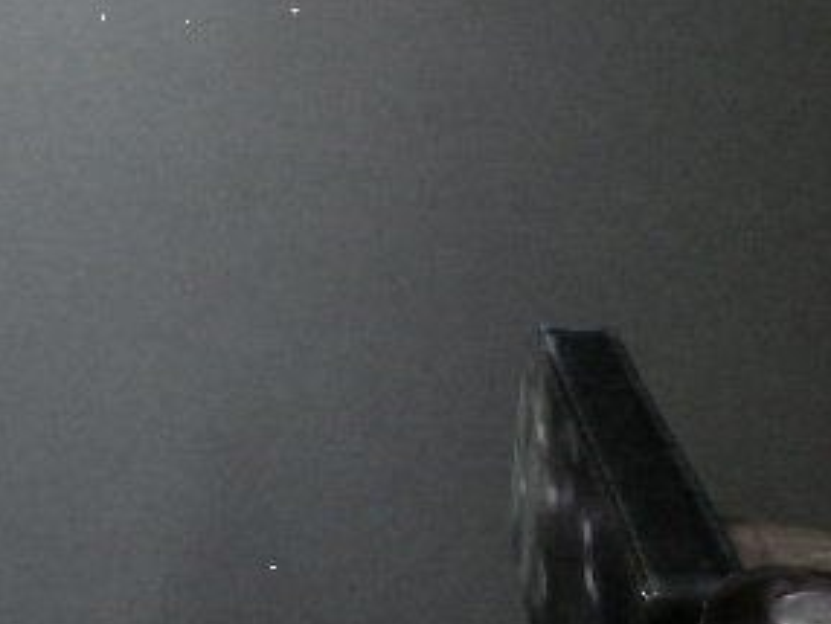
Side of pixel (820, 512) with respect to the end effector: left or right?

right

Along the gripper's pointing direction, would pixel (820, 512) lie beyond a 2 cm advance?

yes

